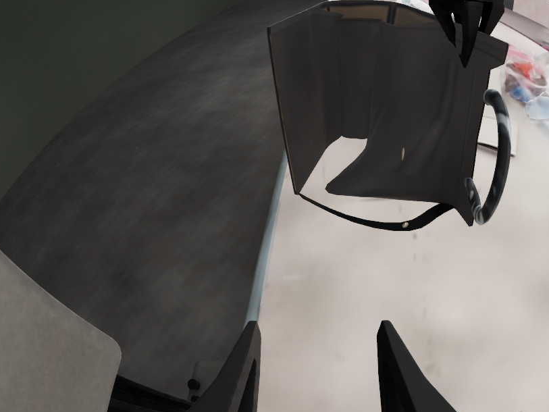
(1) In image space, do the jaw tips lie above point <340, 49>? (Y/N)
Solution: N.
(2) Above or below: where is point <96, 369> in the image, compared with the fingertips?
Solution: Below.
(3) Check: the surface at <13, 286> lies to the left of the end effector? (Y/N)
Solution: Y.
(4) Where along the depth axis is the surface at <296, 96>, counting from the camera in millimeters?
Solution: 325
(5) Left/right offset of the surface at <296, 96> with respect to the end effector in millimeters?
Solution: left 23
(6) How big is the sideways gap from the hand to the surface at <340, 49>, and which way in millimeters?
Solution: right 34
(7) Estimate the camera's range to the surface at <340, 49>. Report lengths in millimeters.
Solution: 374
